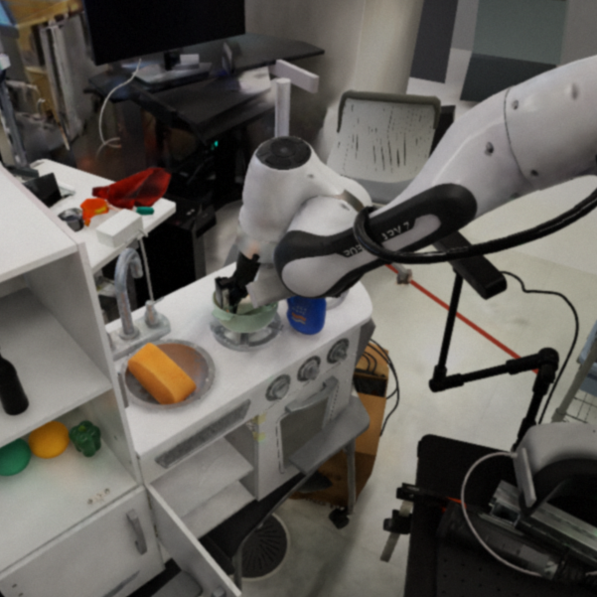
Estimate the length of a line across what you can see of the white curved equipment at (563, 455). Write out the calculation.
Real size ≈ 11.3 cm
Endpoints: (561, 422), (566, 495)
Apparent size = √((566 − 561)² + (495 − 422)²) = 73 px
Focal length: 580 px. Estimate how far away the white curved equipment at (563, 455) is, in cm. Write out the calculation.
Depth = focal length × real size / apparent size = 580 × 11.3 / 73 = 89.8 cm
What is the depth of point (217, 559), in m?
1.223
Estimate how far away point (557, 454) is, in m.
0.875
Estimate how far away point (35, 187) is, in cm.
170.1
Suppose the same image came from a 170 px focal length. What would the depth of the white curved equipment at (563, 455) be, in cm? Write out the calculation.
Depth = focal length × real size / apparent size = 170 × 11.3 / 73 = 26.3 cm
